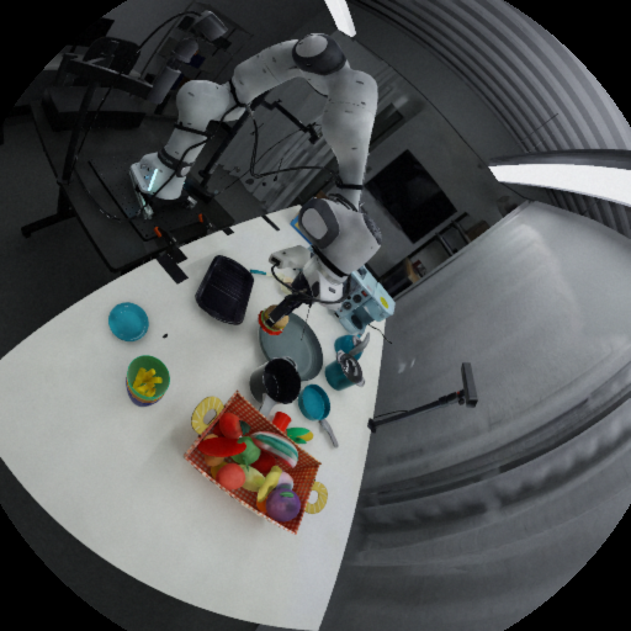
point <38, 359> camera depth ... 267 mm.
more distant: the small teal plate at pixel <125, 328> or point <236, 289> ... Point <236, 289>.
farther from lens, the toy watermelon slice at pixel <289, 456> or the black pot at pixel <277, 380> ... The black pot.
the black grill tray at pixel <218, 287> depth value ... 718 mm.
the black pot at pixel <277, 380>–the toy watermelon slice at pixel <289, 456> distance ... 251 mm.
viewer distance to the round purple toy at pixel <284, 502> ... 381 mm.
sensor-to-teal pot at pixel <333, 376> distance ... 821 mm.
